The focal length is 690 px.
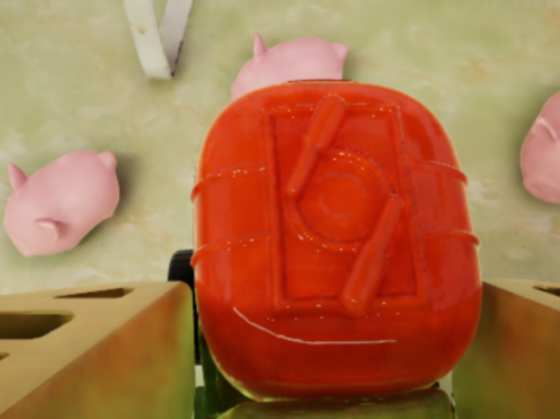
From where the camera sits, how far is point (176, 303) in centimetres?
6.2

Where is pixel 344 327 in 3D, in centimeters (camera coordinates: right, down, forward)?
(0.5, 0.9, 5.4)

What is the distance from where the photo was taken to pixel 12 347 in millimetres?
38

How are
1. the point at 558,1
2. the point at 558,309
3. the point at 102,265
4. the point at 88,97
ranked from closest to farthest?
the point at 558,309 < the point at 102,265 < the point at 88,97 < the point at 558,1

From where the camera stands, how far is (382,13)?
1.048 ft

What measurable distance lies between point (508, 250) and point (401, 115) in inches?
8.88

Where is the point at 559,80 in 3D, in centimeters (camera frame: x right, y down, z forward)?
(12.2, -5.7, 30.5)

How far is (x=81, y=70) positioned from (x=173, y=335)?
0.877 ft

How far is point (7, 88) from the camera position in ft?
0.989

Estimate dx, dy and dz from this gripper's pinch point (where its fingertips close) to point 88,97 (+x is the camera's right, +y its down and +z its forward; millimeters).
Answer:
(-88, -62, 226)

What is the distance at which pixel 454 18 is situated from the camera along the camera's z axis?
1.045 ft

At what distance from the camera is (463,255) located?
0.058 metres

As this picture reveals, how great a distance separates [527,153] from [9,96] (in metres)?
0.217

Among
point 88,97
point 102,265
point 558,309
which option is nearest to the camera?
point 558,309

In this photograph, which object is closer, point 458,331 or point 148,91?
point 458,331

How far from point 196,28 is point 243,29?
0.021 meters

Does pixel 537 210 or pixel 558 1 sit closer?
pixel 537 210

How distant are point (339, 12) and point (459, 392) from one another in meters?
0.271

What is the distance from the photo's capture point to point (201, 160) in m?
0.062

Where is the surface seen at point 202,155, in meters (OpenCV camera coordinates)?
(-0.007, -0.005, 0.062)

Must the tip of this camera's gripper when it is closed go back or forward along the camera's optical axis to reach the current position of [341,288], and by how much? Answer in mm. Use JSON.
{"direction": "back", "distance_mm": 20}

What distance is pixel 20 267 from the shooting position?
0.879ft

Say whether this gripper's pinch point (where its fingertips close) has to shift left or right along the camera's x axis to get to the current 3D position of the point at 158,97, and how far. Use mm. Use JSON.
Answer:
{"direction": "left", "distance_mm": 58}

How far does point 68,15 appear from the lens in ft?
1.044

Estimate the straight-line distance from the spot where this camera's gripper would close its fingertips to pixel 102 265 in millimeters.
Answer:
209

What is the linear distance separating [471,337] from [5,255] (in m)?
0.245
